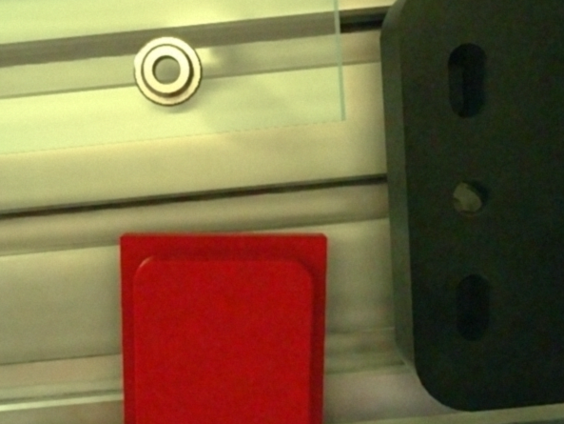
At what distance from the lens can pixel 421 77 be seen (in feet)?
0.272

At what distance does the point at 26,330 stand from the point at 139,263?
1.46 inches

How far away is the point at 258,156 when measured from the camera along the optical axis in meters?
0.101

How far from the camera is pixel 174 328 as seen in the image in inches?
3.08

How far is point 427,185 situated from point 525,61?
0.023 meters

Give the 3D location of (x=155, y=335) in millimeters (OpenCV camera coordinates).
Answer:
(-19, 18, 78)

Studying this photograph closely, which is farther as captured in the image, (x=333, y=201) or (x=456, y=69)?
(x=333, y=201)

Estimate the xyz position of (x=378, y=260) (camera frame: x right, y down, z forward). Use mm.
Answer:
(18, 9, 106)

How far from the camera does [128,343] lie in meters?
0.083

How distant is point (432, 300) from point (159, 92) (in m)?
0.056

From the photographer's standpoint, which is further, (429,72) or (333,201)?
(333,201)

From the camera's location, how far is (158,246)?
0.267 ft

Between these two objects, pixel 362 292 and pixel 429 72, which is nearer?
pixel 429 72

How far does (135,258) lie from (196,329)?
1.4cm

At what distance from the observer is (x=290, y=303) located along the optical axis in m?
0.080

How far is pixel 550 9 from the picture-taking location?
8.3 cm

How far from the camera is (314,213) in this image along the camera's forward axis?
4.42 inches

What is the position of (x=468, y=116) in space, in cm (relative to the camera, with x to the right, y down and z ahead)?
(2.9, -1.5, 8.8)

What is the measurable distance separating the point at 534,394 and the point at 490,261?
0.94 inches

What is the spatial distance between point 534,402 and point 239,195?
63 mm

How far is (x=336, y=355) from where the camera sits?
0.117m
